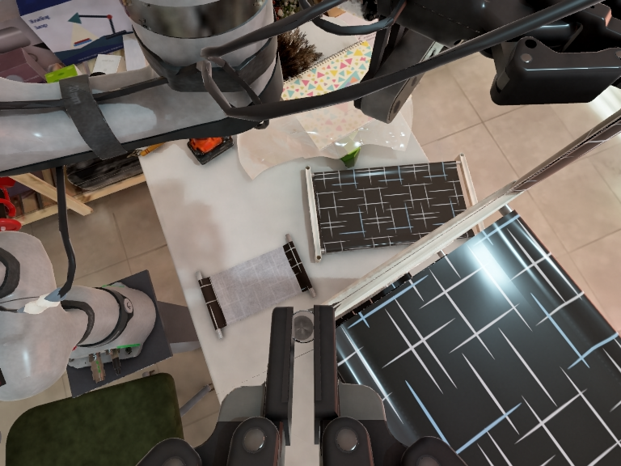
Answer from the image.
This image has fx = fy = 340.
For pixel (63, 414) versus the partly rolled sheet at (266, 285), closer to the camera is the partly rolled sheet at (266, 285).
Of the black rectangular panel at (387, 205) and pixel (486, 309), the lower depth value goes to pixel (486, 309).
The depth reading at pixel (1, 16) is 102.6 cm.
